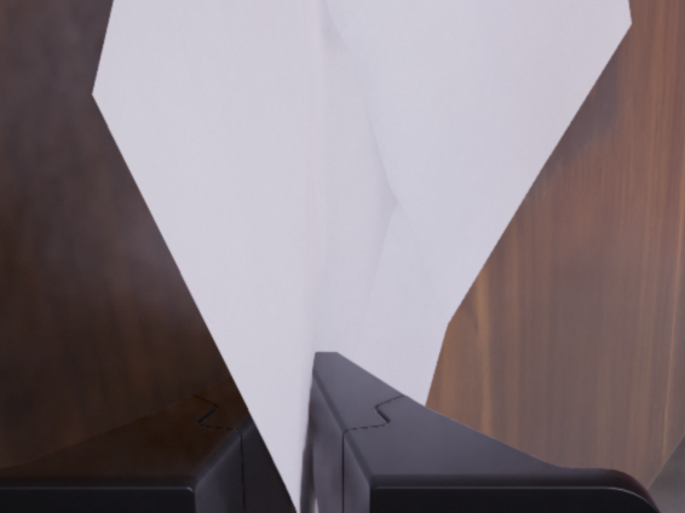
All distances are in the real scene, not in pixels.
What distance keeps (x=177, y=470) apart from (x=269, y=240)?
2.4 centimetres

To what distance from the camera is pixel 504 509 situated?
0.104 metres

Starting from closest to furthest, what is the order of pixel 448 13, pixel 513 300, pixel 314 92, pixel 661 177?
pixel 314 92
pixel 448 13
pixel 513 300
pixel 661 177

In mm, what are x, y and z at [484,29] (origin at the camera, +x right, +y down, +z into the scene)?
(39, -62, 292)

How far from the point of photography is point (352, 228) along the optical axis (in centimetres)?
23.9

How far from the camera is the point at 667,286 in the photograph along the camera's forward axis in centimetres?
48.9

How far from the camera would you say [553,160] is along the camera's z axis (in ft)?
1.182

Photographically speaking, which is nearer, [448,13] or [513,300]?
[448,13]

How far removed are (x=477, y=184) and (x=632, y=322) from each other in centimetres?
18.2

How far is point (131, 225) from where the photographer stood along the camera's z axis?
0.211 meters

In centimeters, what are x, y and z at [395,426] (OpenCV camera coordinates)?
(0.6, 1.9, 12.5)

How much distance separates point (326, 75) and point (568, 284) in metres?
0.198

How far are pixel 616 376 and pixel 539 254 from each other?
0.118m

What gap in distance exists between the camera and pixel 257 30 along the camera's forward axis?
0.380 ft

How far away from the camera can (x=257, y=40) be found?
11.5 cm

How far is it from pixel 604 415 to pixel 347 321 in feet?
0.842

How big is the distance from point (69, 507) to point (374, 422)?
1.49 inches

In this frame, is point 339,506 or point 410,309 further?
point 410,309

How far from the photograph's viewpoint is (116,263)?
21.0 centimetres

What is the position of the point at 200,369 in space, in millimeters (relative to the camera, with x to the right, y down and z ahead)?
(-31, 25, 239)

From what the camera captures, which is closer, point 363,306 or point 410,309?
point 363,306

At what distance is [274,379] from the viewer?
0.103m

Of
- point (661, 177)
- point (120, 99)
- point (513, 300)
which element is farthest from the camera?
point (661, 177)
